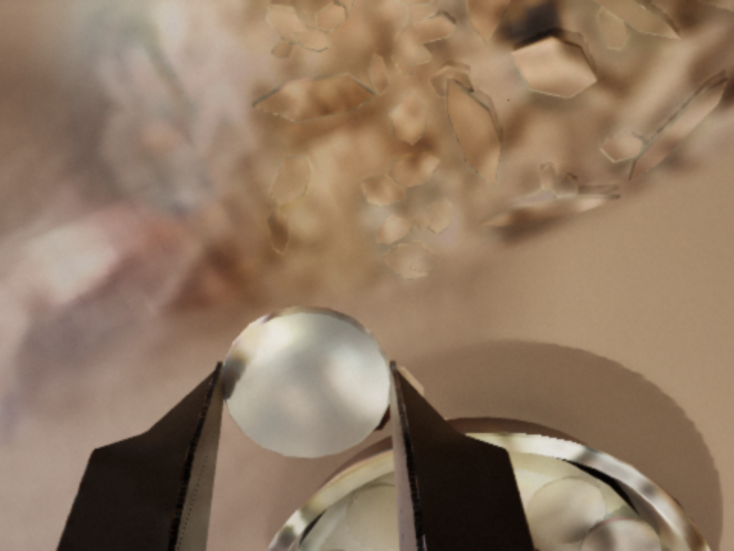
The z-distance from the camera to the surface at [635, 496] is 33.6 centimeters.
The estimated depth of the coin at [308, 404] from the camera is 15.7 centimeters.
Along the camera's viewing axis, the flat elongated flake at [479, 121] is 29.3 centimeters out.
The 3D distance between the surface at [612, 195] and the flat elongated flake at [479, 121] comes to 4.5 centimeters.
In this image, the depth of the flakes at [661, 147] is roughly 29.9 centimeters.
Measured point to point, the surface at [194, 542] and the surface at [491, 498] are 3.5 centimeters apart.
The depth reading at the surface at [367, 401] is 15.7 centimeters.
